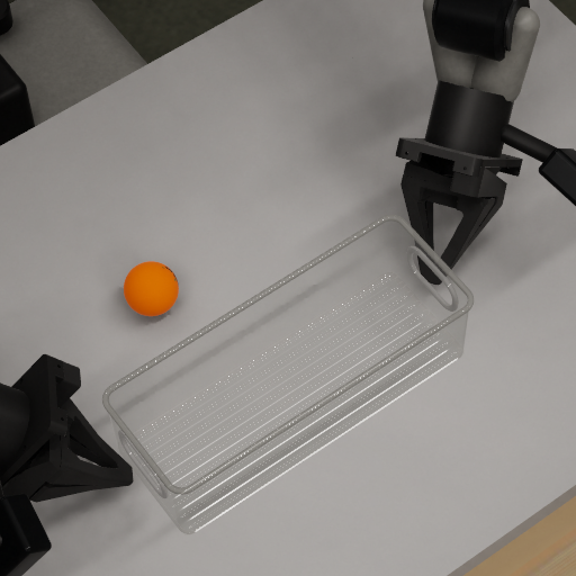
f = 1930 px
Prompt: How far does the clear plastic bin at (300, 340) lie from the point of view of this shot?
Response: 4.7 feet

Prompt: Measure the orange ping pong ball at (160, 295) to the clear plastic bin at (300, 340), straight line.
Response: 0.4 feet

Prompt: How much farther from the viewer is the point at (15, 44) than the point at (448, 171)?
Response: 2.3 feet

